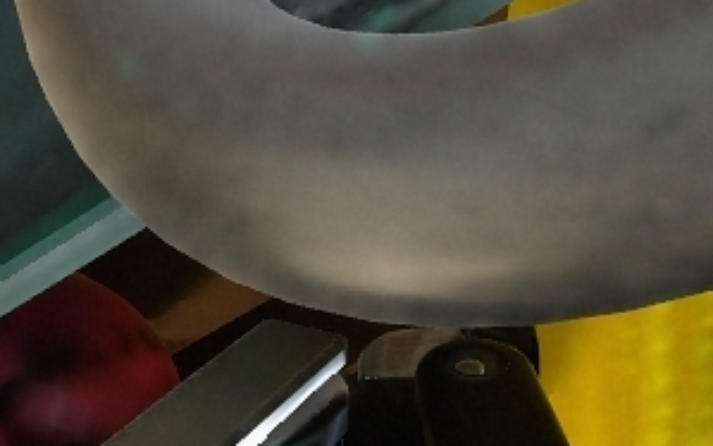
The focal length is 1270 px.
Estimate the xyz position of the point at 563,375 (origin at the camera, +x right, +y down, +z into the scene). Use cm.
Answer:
(2.5, 1.8, 15.2)

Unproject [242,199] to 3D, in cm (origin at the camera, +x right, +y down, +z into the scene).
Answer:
(-0.7, -0.2, 8.0)

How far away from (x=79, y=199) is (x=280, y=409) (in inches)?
1.26

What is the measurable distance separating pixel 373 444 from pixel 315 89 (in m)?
0.053

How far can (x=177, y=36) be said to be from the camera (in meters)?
0.088

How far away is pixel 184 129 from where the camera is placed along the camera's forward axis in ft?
0.274

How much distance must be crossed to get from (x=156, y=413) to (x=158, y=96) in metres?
0.035

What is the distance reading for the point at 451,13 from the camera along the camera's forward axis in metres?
0.121

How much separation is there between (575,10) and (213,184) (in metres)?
0.026

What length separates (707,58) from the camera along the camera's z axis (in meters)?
0.067

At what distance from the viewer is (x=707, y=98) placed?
2.61 inches

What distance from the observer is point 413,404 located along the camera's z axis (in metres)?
0.129

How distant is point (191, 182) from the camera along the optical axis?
0.083 meters

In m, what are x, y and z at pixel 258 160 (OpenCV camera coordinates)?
(-0.006, -0.004, 0.079)

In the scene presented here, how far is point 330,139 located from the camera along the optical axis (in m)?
0.076

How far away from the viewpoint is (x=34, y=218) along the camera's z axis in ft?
0.462
